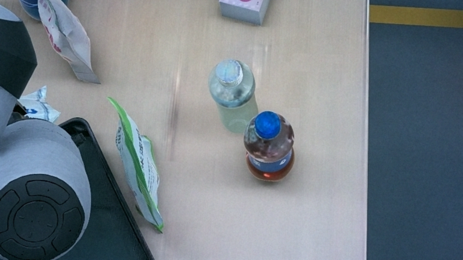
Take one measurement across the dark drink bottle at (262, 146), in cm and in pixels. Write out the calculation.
Actual size ~ 5.8 cm
Opposite edges: (245, 147), (292, 146)
Apparent size = sqrt((292 - 245)**2 + (147 - 146)**2) = 47 px
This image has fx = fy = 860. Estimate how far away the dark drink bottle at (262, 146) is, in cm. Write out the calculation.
Distance from the camera = focal length * actual size / apparent size = 860 * 5.8 / 47 = 106.1 cm
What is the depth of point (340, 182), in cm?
114.4
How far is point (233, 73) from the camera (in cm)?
104.0
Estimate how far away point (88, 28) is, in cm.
125.9
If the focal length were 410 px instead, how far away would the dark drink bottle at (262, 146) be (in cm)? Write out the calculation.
Distance from the camera = focal length * actual size / apparent size = 410 * 5.8 / 47 = 50.6 cm
